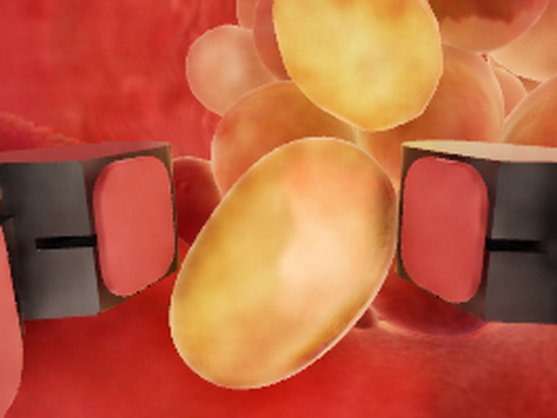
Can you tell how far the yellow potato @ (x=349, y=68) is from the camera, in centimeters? 16.5 centimeters
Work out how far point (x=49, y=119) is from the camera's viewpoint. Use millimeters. 199 millimeters
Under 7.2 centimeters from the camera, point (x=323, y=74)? no
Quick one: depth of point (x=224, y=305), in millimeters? 147 millimeters
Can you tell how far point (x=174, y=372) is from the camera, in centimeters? 17.0 centimeters
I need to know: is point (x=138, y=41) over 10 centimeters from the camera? yes
